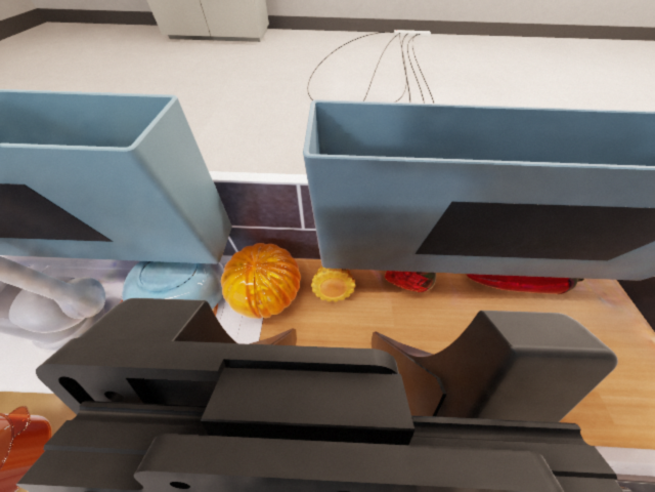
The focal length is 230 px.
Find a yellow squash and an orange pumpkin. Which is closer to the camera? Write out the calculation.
Yellow squash: at (343, 282), depth ≈ 19.7 cm
Orange pumpkin: at (271, 275), depth ≈ 17.6 cm
Depths: 17.6 < 19.7
Closer to the camera: orange pumpkin
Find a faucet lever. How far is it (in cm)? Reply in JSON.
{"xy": [84, 291], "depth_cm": 16.0}
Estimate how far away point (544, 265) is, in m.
0.154
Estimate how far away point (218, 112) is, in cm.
143.1
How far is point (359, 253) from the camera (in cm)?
14.9
